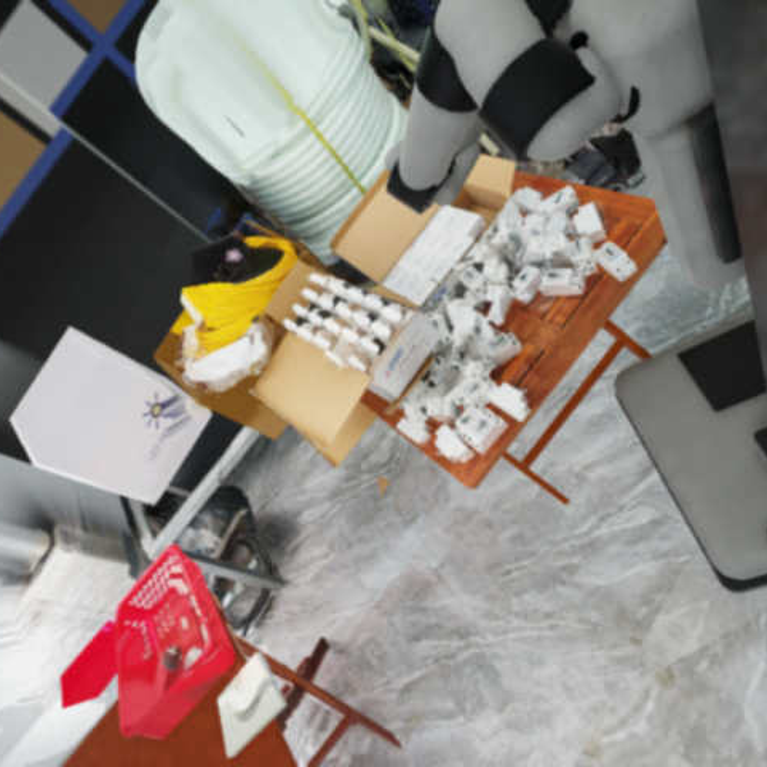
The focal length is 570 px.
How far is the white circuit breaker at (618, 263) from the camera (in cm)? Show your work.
Physical size ≈ 6.9 cm
Edges: (600, 248), (631, 274)
Apparent size = √((631 − 600)² + (274 − 248)²) = 40 px
Depth = focal length × physical size ÷ apparent size = 570 × 6.9 ÷ 40 = 98.3 cm
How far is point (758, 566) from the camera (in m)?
1.002
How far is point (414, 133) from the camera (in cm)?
67.9
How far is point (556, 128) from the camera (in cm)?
52.0
